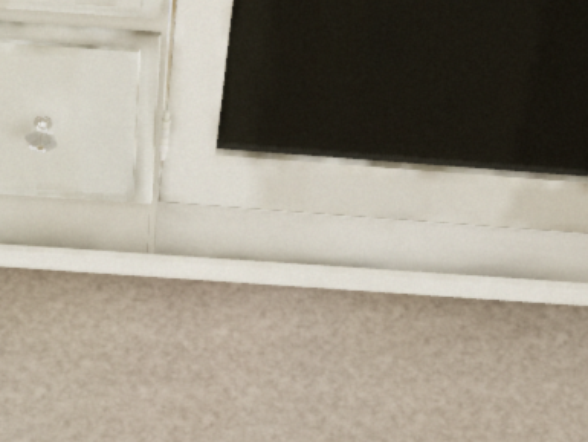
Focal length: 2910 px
- Estimate the camera's range to the spot at pixel [74, 182].
1) 181 centimeters
2) 503 centimeters
3) 302 centimeters
- 3)
- Quick one: depth of the spot at pixel [167, 370]?
1) 81 centimeters
2) 306 centimeters
3) 196 centimeters
4) 126 centimeters
- 2)
- Has the spot at pixel [533, 291] got more than 200 centimeters of space between it and the camera?
1) Yes
2) No
- 1)
- Please tell me the depth of the spot at pixel [451, 236] as seen from the camera.
1) 670 centimeters
2) 1445 centimeters
3) 311 centimeters
- 3)
- Estimate the distance between the camera and the spot at pixel [248, 259].
1) 69 centimeters
2) 148 centimeters
3) 315 centimeters
4) 671 centimeters
- 3)
- How far into the scene is the spot at pixel [294, 176], counting from the camera?
1) 664 centimeters
2) 449 centimeters
3) 982 centimeters
4) 303 centimeters
- 4)
